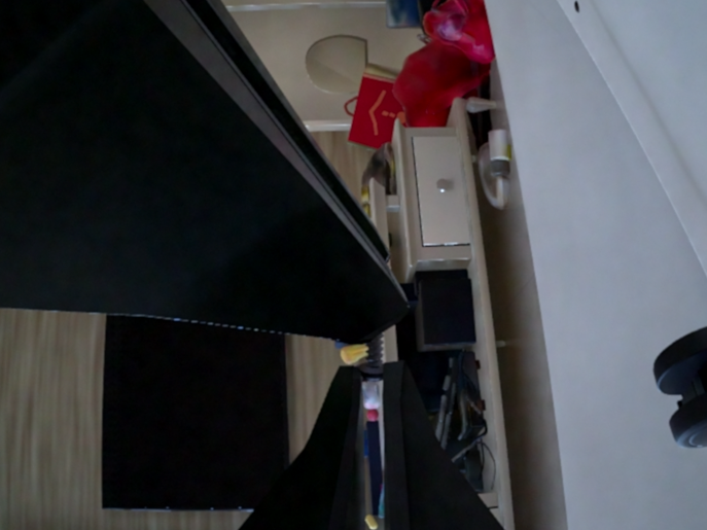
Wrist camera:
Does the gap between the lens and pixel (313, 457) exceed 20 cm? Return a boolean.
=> false
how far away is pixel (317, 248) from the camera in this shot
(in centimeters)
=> 11.0
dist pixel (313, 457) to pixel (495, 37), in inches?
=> 29.8
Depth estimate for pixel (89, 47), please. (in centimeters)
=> 7.9
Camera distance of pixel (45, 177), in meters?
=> 0.089
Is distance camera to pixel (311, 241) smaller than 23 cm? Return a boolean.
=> true
